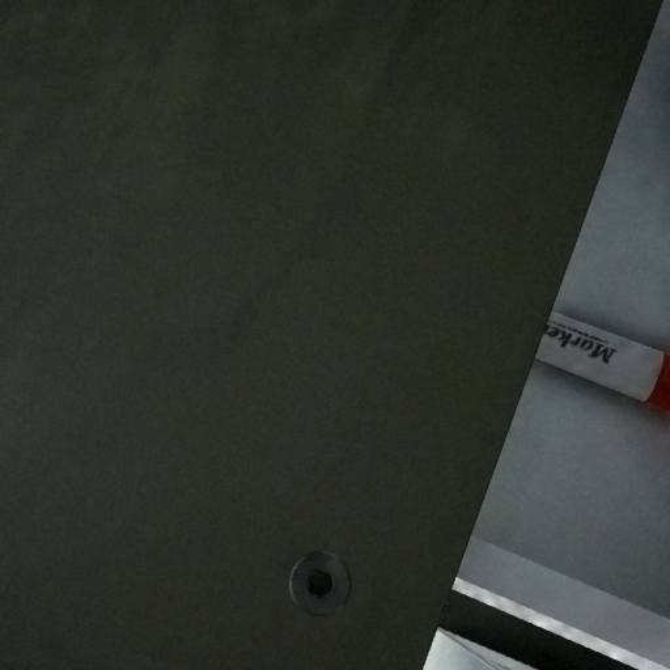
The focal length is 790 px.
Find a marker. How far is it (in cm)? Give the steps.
Location: (607, 352)
Edges: (591, 380), (609, 332)
Size in pixels = sqrt((609 - 591)**2 + (380 - 332)**2) = 51 px
True size ~ 2.0 cm
Distance = focal length * true size / size in pixels = 790 * 2.0 / 51 = 31.0 cm
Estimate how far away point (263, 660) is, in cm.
11.2
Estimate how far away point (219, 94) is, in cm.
13.8
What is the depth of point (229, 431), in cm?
12.2
